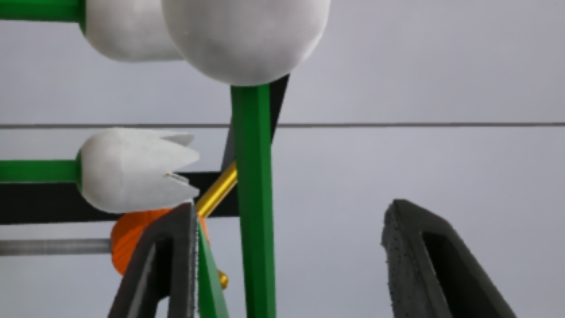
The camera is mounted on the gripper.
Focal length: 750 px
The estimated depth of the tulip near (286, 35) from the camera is 119 millimetres.
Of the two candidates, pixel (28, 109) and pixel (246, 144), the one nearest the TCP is pixel (246, 144).
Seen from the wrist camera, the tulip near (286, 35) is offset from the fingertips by 2 millimetres to the left.
